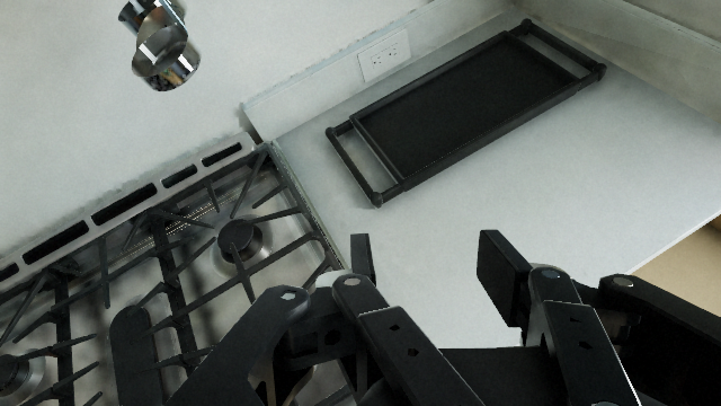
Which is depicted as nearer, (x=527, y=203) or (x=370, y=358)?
(x=370, y=358)

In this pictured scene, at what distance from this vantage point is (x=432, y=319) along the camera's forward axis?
0.608m

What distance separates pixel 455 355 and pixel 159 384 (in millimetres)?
719

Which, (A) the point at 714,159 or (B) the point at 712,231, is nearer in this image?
(A) the point at 714,159

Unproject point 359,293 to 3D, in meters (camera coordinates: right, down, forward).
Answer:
(0.000, 0.025, 0.113)

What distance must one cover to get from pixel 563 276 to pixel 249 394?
0.305ft

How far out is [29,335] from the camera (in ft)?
2.657

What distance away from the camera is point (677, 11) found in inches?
26.38

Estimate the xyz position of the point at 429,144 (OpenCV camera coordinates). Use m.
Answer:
(0.130, -0.109, 0.763)

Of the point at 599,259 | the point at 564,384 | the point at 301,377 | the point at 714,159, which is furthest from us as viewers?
the point at 714,159

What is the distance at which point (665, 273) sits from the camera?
732 mm

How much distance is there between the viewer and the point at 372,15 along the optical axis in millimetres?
848

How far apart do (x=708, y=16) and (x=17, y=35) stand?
41.29 inches

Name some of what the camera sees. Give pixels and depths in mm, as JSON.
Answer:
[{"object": "black griddle tray", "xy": [463, 94], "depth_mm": 813}]

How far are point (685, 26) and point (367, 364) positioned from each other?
851 millimetres

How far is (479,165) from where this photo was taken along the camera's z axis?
74.0 cm

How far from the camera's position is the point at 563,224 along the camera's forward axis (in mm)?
640

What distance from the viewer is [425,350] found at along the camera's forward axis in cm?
8.4
